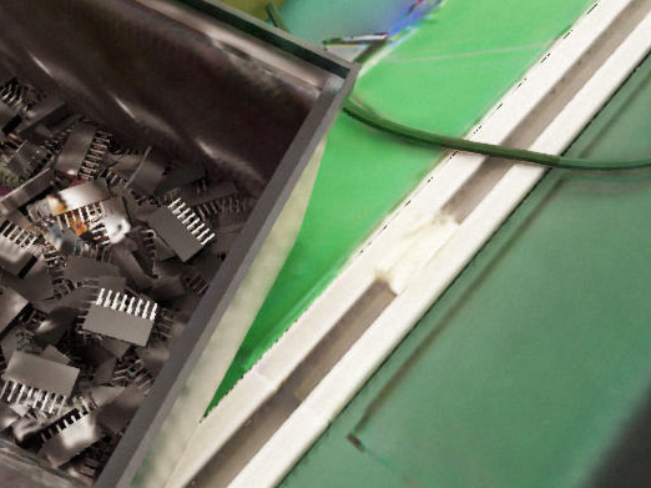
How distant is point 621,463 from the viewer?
0.862 ft

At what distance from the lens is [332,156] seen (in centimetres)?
27.8

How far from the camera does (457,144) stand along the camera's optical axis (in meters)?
0.282

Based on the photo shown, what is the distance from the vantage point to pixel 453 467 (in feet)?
0.824

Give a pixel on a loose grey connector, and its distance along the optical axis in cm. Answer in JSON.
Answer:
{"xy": [53, 378], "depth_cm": 17.0}

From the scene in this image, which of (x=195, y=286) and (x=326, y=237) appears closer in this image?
(x=195, y=286)

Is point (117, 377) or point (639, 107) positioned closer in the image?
point (117, 377)

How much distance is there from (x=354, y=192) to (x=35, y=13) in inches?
5.89

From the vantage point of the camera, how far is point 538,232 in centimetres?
29.6

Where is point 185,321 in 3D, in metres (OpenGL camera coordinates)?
(-0.047, -0.026, -0.194)

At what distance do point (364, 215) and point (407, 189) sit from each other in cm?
2.5

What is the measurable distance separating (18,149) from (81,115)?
27mm

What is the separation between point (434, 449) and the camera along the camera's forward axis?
252 mm

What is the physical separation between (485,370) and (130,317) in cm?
16.1

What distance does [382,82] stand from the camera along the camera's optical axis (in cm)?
29.7

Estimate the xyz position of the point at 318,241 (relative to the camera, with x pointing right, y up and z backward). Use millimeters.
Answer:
(-3, 1, -262)

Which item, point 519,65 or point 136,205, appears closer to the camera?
point 136,205

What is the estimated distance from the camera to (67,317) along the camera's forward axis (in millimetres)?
189
